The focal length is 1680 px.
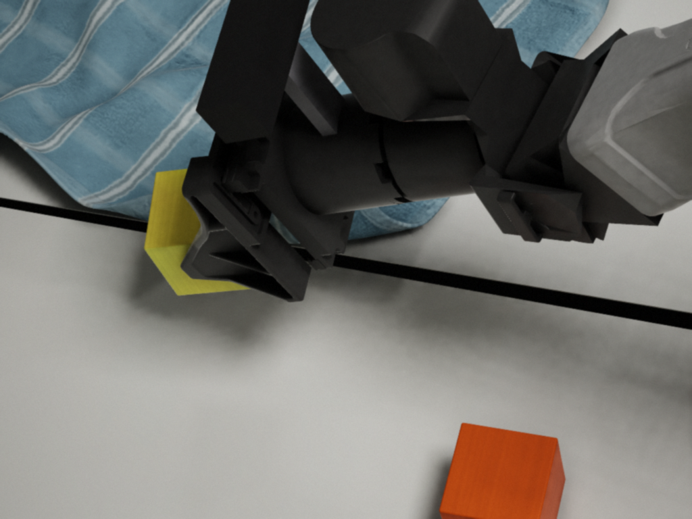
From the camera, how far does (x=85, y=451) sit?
3.115 ft

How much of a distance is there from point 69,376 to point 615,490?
0.322 m

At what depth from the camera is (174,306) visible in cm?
98.9

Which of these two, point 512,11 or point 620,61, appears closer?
point 620,61

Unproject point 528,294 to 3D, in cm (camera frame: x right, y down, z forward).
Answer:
(10.4, 2.0, 96.0)

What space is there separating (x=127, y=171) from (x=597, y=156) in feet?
1.391

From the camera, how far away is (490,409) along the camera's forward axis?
91.5 centimetres

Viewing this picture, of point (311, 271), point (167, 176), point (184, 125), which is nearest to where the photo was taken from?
point (167, 176)

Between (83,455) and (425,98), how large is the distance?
0.330 meters

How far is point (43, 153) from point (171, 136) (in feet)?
0.259

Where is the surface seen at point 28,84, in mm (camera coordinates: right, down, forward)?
(-206, -114, 1094)

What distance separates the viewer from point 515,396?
91.6 cm

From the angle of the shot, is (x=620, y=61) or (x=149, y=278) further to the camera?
(x=149, y=278)

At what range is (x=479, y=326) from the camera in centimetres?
94.3

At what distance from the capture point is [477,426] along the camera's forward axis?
2.805 ft

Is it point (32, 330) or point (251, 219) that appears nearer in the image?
point (251, 219)

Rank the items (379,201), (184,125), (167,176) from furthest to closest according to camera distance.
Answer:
1. (184,125)
2. (167,176)
3. (379,201)

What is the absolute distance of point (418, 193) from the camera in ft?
2.607

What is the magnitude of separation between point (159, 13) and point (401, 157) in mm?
375

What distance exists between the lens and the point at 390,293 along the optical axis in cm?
96.6

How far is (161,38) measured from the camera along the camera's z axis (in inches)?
43.19

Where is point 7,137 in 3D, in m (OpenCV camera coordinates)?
(-0.217, -0.078, 1.082)

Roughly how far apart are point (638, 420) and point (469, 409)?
0.091 meters
